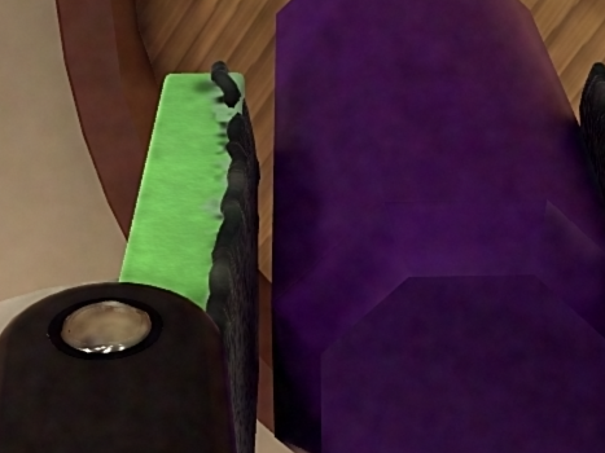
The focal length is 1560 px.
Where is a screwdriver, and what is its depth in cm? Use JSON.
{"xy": [448, 351], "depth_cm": 9.5}
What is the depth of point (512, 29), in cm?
13.2
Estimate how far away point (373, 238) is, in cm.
9.5
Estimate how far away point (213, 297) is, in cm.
8.9
